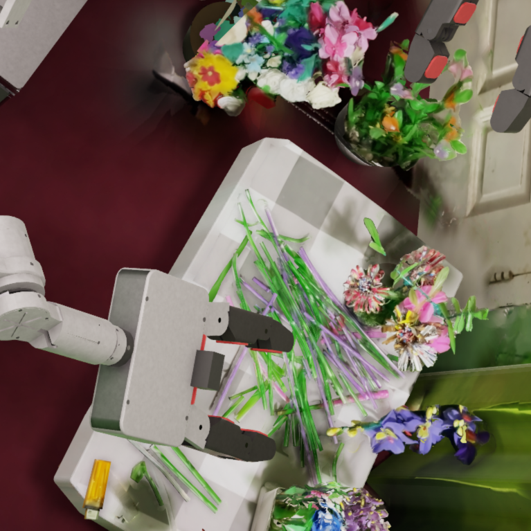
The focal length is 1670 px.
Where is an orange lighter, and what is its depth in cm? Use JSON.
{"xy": [98, 473], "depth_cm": 227.5}
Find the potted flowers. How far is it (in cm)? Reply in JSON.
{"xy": [378, 289], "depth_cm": 229.9}
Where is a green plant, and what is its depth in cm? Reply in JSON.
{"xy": [383, 123], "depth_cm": 261.0}
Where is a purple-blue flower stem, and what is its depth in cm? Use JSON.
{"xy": [383, 435], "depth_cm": 241.7}
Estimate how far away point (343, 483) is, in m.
2.431
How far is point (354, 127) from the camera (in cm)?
266.6
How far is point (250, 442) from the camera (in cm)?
192.1
